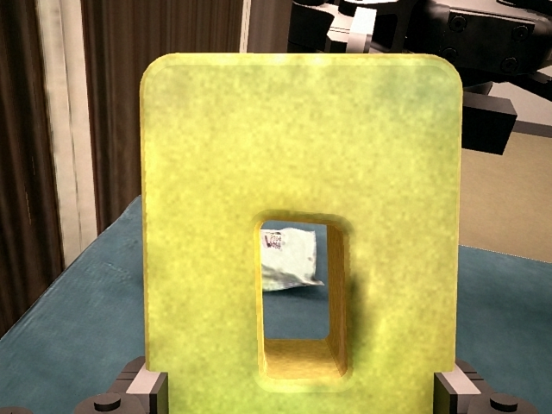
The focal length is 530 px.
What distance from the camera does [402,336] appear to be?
118mm

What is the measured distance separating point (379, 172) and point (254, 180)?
0.090 ft

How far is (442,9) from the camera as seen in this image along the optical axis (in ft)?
0.656

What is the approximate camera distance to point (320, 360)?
0.130 m

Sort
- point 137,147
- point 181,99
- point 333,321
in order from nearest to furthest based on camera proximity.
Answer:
point 181,99, point 333,321, point 137,147

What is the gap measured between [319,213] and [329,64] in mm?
32

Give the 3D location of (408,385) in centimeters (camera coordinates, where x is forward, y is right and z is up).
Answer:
(11.9, 3.0, -4.0)

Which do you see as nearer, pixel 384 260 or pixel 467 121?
pixel 384 260

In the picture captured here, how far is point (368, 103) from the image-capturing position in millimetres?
113

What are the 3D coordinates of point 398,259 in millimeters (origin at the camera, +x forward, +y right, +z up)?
(117, 27, -12)

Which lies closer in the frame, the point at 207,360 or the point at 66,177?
the point at 207,360

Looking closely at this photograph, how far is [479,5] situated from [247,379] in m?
0.170

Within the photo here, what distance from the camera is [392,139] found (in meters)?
0.114

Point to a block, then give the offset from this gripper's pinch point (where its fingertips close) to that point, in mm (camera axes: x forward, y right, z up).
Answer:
[364,178], offset (-29, 14, 52)

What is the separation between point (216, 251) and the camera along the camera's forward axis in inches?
4.59

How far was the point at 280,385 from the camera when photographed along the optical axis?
0.393 ft

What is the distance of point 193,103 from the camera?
0.113 meters

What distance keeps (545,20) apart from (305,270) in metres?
0.388
